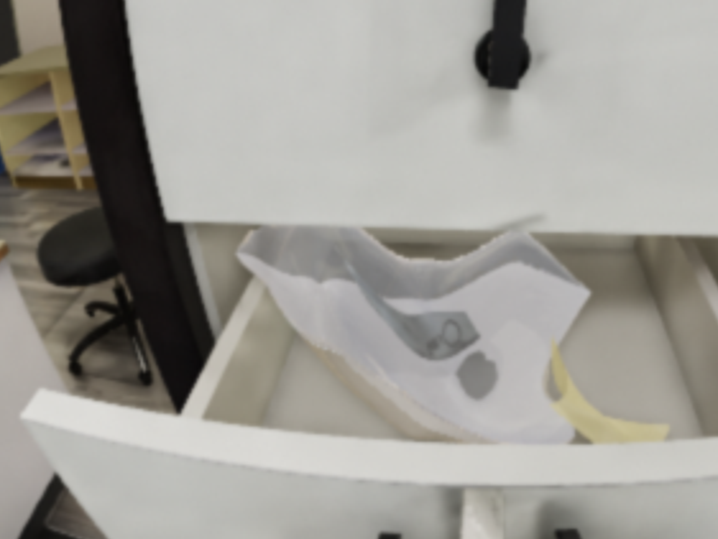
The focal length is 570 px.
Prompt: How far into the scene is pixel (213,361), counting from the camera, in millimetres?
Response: 295 mm.

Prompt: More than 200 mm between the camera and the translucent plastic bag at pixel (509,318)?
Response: Yes.

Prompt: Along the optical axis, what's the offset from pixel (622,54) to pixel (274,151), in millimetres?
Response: 54 mm.

